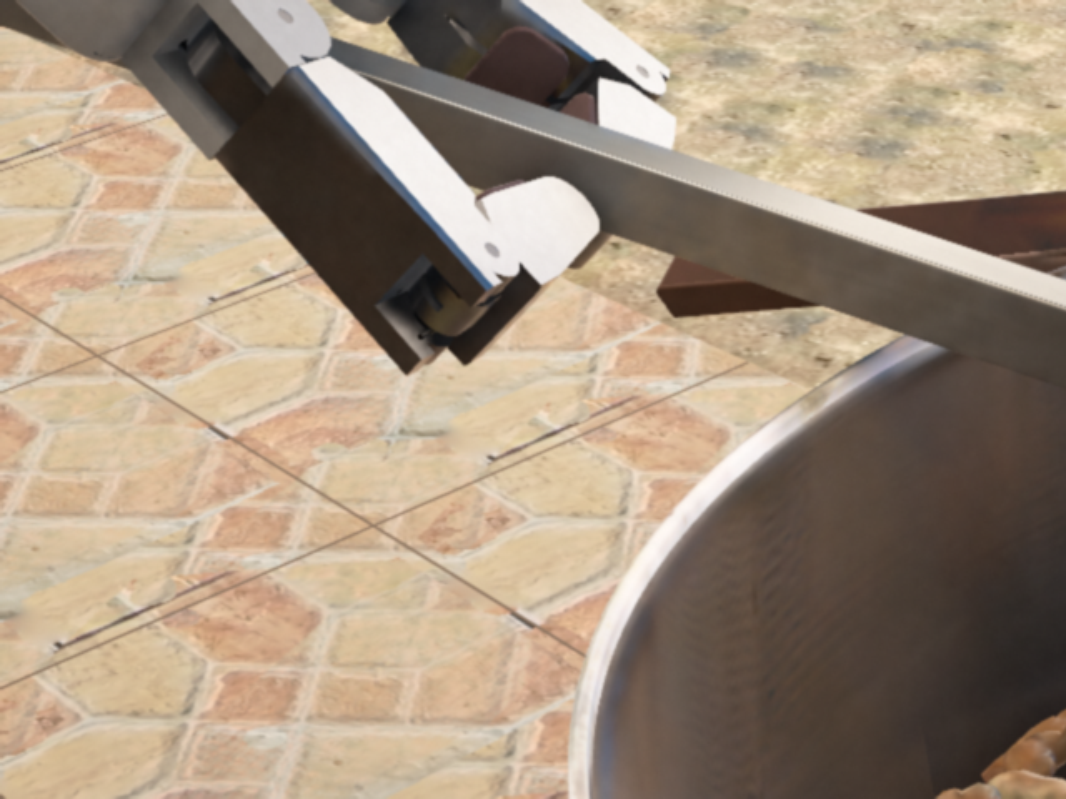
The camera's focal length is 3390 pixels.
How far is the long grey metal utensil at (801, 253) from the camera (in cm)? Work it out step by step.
Actual size ≈ 2.8 cm
Edge pixels: (788, 294), (820, 198)
Size in pixels = √((820 − 788)² + (294 − 198)²) = 101 px
Distance from the camera = focal length × actual size ÷ size in pixels = 3390 × 2.8 ÷ 101 = 94.0 cm
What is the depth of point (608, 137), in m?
0.918
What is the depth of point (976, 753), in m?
0.948
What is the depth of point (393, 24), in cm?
97.5
